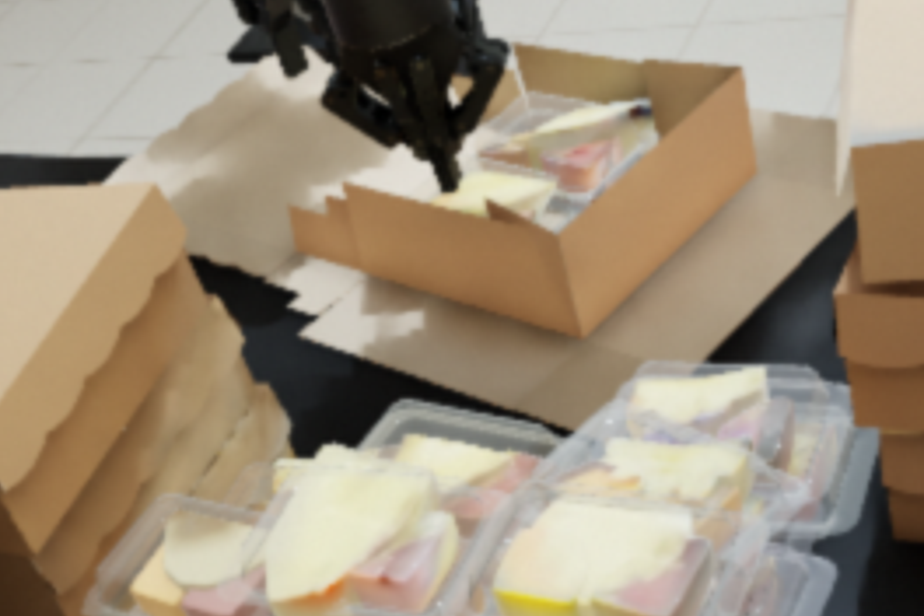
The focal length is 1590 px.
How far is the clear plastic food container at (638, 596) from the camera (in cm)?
71.8
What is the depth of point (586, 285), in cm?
106.8
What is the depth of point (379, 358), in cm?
114.2
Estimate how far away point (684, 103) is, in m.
1.166
